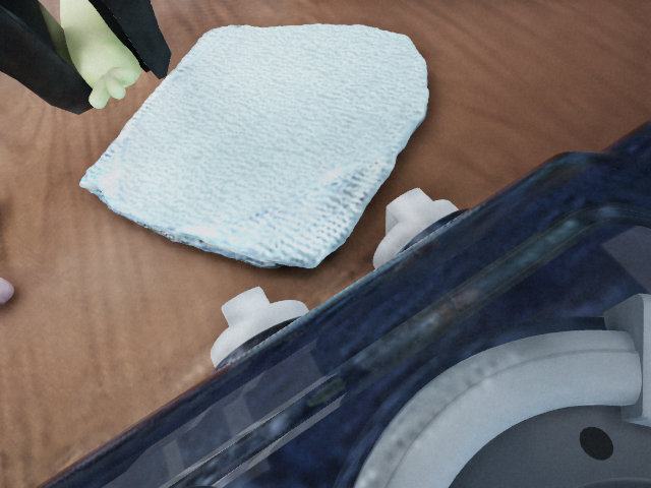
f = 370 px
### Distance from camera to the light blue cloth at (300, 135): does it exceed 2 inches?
Yes.

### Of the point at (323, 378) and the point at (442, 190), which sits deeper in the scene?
The point at (442, 190).

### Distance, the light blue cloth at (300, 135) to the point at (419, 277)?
3.7 inches.

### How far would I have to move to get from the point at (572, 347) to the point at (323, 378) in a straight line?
1.5 inches.

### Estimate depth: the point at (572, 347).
2.0 inches.

